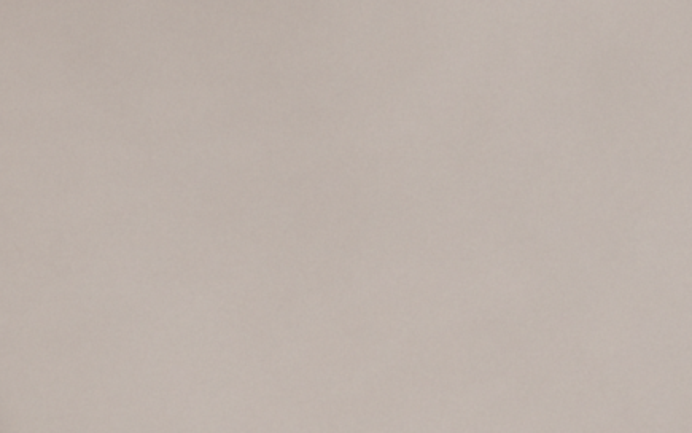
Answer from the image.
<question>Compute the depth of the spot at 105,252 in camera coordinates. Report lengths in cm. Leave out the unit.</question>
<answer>36.5</answer>
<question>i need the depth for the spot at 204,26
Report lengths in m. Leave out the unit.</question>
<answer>0.363</answer>
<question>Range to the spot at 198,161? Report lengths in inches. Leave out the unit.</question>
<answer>14.4</answer>
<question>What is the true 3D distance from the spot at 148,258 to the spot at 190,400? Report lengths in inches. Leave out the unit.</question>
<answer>1.7</answer>
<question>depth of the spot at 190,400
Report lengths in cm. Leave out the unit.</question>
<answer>37.2</answer>
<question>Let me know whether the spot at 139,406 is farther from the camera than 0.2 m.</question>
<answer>Yep</answer>
